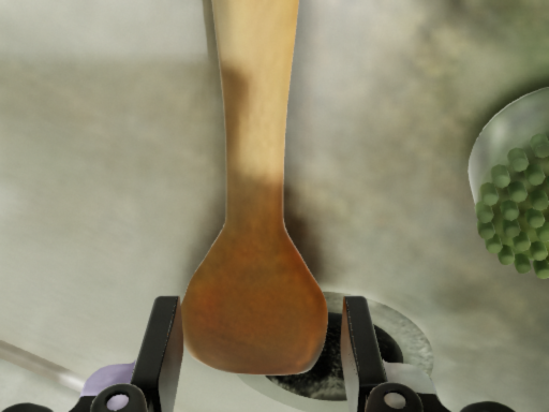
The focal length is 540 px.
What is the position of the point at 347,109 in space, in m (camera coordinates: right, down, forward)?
(0.027, -0.036, 0.202)

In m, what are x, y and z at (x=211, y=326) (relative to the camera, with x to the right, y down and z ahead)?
(-0.032, 0.062, 0.277)

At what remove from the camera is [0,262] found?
283mm

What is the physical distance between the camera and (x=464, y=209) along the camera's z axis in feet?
0.74

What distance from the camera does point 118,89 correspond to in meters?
0.21

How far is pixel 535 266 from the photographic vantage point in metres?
0.20

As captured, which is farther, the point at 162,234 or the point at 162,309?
the point at 162,234

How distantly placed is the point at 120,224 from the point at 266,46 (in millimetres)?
125

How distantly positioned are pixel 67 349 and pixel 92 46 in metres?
0.20

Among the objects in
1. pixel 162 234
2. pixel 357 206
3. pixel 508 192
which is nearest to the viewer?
pixel 508 192

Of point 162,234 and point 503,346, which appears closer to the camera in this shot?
point 162,234

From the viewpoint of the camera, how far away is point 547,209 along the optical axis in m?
0.18

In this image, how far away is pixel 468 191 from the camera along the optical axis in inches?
8.62

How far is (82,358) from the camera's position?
1.083 ft

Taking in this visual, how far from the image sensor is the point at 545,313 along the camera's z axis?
10.24 inches

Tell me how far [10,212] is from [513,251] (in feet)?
0.72

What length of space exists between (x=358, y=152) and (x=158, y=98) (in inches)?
3.18
